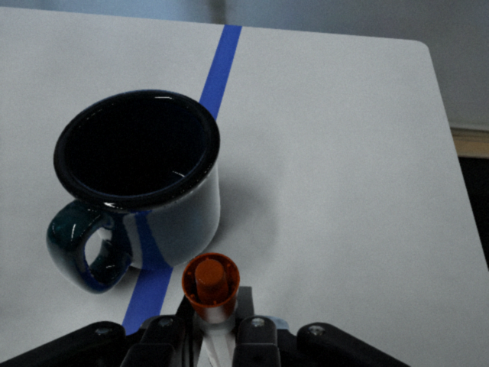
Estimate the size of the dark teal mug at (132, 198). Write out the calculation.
Actual size ≈ 12.4 cm
Edges: (132, 265), (134, 90)
Size in pixels = √((134 - 132)² + (265 - 90)²) = 175 px
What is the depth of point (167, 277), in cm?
27.8
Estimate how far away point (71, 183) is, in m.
0.214
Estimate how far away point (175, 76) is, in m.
0.427
